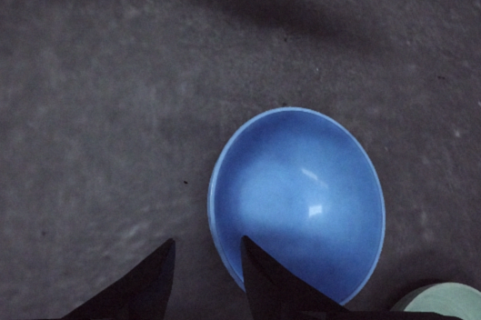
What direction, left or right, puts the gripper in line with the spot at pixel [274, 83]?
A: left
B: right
B
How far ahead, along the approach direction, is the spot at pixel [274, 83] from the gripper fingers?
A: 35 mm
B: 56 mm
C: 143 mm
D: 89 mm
C
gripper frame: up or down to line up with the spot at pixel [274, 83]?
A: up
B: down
A
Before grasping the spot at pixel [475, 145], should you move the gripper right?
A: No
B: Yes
B
